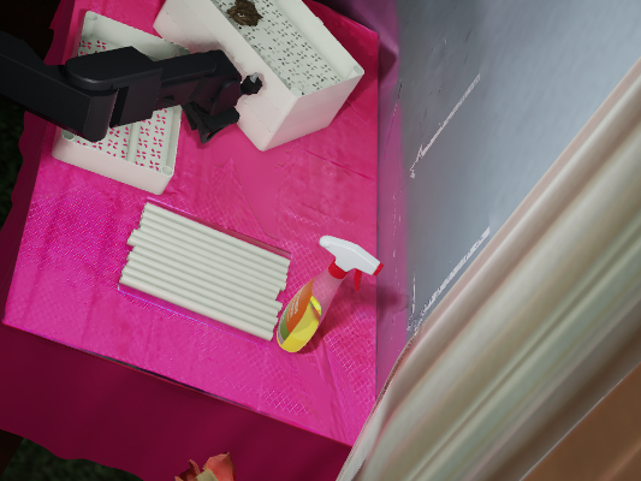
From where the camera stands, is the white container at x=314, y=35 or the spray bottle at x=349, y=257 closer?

spray bottle

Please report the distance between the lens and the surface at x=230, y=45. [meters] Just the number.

3.22

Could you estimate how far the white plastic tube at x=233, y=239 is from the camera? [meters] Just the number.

3.04

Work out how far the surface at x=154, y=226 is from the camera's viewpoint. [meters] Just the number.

2.97

